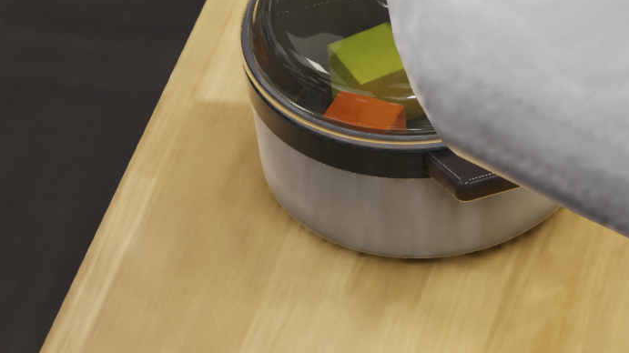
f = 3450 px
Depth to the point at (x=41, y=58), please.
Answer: I'd say 2.47 m.
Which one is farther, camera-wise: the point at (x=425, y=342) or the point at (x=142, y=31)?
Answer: The farther one is the point at (x=142, y=31).
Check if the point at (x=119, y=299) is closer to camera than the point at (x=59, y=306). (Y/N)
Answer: Y
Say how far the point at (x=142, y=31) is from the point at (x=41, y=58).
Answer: Around 0.08 m.
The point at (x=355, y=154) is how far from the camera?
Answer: Looks like 1.17 m.
